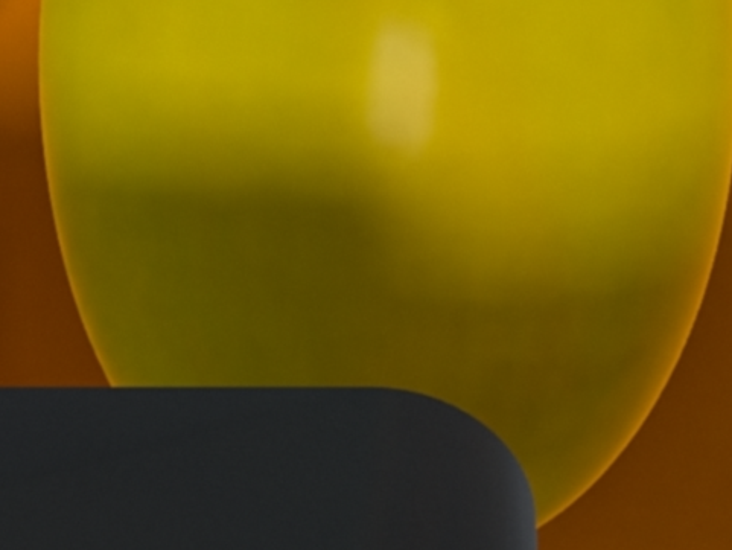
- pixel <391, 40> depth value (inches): 4.2
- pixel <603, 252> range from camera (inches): 4.6
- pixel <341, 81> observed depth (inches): 4.2
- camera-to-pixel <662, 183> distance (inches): 4.6
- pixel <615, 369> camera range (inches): 4.8
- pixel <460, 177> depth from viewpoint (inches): 4.3
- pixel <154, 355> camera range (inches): 4.9
